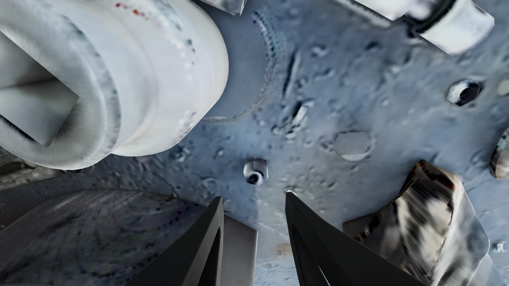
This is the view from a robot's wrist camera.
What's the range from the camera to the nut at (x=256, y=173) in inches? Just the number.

5.5

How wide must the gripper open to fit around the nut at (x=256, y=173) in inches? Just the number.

0.6

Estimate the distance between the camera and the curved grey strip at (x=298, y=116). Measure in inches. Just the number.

4.7

